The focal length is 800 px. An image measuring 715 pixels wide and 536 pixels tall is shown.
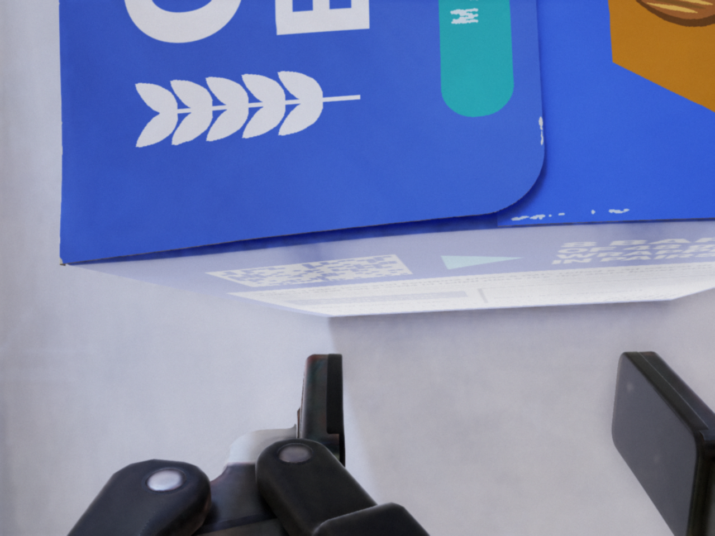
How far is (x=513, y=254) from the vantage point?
0.104 m

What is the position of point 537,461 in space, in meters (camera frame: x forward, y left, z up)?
(0.209, -0.047, -0.051)

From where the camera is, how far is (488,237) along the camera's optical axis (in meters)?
0.089

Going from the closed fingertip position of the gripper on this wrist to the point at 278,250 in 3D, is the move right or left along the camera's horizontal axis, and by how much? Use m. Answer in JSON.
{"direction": "left", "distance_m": 0.034}

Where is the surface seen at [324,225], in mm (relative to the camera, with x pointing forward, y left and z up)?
(85, 4, 5)

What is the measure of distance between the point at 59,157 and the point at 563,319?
0.515ft

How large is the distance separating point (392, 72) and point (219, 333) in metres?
0.153

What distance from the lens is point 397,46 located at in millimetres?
88

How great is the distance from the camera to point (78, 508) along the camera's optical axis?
0.756 feet

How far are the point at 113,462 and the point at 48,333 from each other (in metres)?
0.043

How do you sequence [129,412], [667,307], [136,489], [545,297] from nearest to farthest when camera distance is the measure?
[136,489]
[545,297]
[667,307]
[129,412]

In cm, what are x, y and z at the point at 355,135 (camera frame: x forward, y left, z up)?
(8.6, 0.0, 1.4)

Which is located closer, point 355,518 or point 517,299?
point 355,518

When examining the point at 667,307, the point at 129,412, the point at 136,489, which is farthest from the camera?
the point at 129,412

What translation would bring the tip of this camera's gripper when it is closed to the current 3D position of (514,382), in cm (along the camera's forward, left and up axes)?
(4.2, -1.7, -0.4)

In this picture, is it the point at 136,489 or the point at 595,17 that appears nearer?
the point at 595,17

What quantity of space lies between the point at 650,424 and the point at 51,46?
0.205 metres

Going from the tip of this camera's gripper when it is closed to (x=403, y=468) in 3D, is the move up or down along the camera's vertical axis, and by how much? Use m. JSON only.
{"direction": "down", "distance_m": 0.028}

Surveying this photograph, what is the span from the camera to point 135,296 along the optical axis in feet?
0.769

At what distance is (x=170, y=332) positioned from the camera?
0.231m

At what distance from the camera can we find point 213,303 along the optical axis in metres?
0.230

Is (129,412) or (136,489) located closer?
(136,489)

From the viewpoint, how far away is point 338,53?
8.9cm

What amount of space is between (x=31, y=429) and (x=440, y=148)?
0.194m

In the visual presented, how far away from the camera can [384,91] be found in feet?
0.286

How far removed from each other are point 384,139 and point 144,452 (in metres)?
0.170

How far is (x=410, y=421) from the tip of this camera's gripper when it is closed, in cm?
5.0
